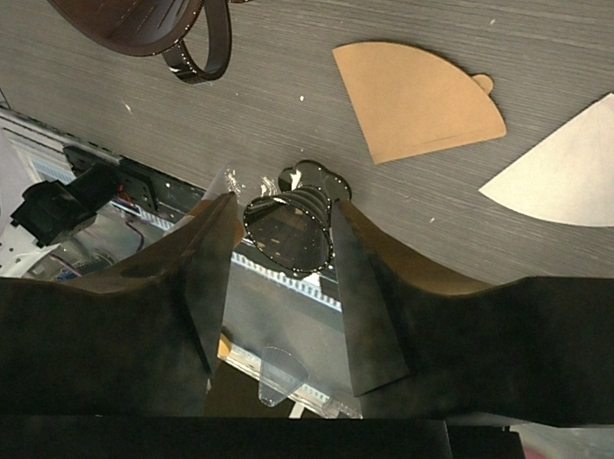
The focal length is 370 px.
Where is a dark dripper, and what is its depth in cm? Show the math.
Location: (309, 247)
Endpoints: (271, 260), (328, 169)
Size in pixels = sqrt((328 - 271)^2 + (260 - 169)^2) = 107 px
Actual size: about 12.2 cm
Depth = focal length * actual size / size in pixels = 370 * 12.2 / 107 = 42.2 cm
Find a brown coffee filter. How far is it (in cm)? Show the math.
Location: (406, 109)
Endpoints: (352, 106), (487, 76)
Size in pixels = sqrt((487 - 352)^2 + (106 - 76)^2) = 138 px
Actual size: about 11.1 cm
Depth = focal length * actual size / size in pixels = 370 * 11.1 / 138 = 29.8 cm
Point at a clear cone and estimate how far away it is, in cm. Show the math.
Location: (277, 368)
Endpoints: (258, 391), (293, 356)
Size in pixels = sqrt((293 - 258)^2 + (391 - 356)^2) = 49 px
Actual size: about 9.9 cm
Depth = focal length * actual size / size in pixels = 370 * 9.9 / 49 = 74.8 cm
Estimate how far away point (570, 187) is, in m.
0.300
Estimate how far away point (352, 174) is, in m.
0.399
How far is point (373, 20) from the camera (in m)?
0.295
